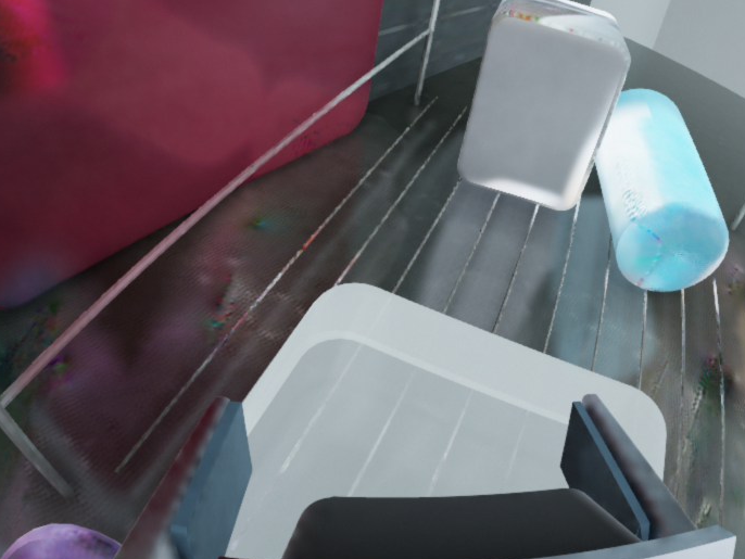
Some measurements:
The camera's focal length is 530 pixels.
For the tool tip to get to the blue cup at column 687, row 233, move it 0.173m to the right, 0.006m up and 0.166m forward.
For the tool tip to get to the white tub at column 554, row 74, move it 0.098m to the right, 0.094m up and 0.217m forward.
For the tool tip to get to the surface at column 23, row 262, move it 0.198m to the left, 0.002m up and 0.122m forward.
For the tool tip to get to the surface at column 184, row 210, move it 0.134m to the left, 0.010m up and 0.211m forward.
